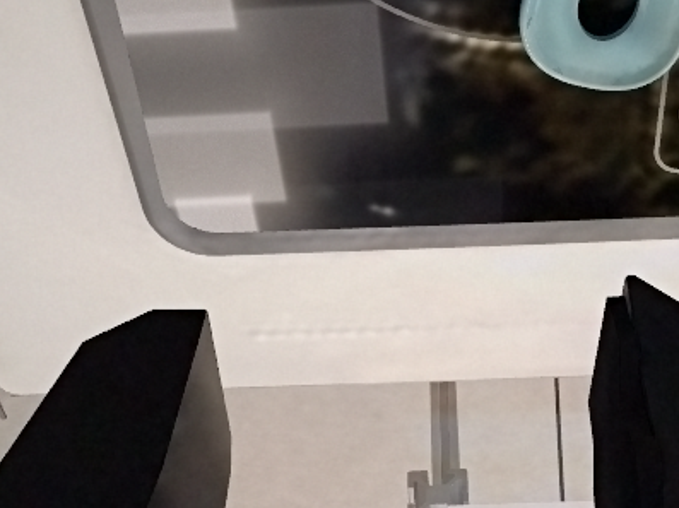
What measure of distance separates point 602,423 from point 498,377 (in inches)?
5.65

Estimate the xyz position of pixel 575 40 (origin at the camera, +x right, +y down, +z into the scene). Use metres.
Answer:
(0.043, -0.039, 0.181)

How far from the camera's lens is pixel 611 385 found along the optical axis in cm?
10.4

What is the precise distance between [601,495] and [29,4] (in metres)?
0.14

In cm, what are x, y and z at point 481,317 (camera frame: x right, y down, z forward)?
(3.4, 1.5, 24.0)

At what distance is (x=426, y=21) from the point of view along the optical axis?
187 mm

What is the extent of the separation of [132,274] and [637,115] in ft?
0.39

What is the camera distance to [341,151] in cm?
20.7

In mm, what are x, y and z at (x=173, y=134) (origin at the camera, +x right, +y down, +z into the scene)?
(-32, -24, 206)

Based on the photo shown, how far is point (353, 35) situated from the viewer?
7.48 inches

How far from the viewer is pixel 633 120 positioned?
7.79 inches

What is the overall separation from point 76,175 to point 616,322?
0.473 ft

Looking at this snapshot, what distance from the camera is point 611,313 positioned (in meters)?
0.11

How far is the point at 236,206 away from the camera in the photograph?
0.712ft

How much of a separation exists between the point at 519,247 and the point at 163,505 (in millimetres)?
145

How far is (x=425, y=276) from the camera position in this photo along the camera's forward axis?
232 millimetres

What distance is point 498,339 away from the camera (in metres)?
0.24
